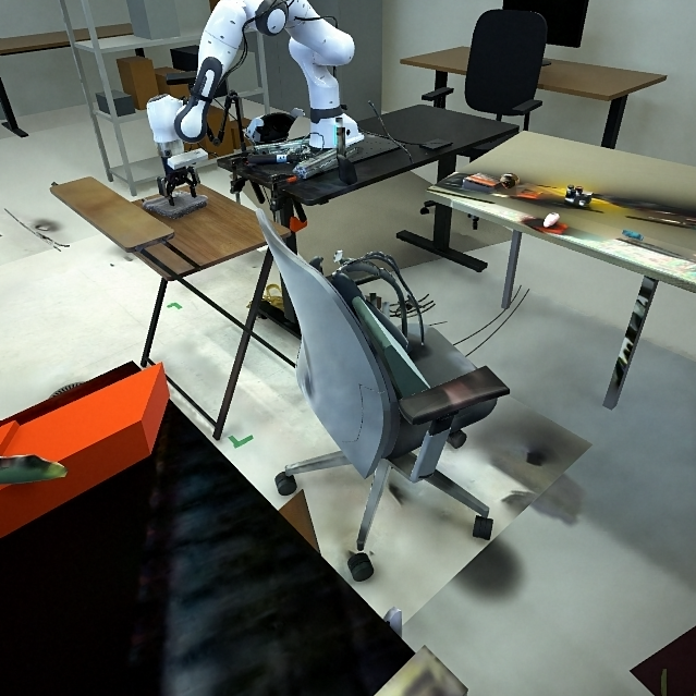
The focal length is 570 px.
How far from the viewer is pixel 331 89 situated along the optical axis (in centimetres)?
209.1

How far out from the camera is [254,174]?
213.7 cm

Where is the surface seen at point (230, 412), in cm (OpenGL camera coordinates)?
(-46.0, -25.1, -224.7)

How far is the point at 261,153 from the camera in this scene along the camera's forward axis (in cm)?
223.5

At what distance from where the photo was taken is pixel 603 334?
102.32 inches

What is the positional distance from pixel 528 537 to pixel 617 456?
505 mm

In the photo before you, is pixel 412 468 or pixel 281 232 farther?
pixel 281 232

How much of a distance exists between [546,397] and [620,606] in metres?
0.865

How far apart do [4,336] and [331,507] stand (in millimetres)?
1864

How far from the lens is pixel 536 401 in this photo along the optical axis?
2.254m

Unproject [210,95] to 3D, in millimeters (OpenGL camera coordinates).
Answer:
(-419, 772, -1756)

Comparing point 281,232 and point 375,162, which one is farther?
point 375,162

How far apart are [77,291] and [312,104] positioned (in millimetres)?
1681

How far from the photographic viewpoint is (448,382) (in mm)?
1349

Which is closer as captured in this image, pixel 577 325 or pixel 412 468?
pixel 412 468

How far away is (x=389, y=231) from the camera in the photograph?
11.520ft

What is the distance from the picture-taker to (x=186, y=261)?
1754 millimetres
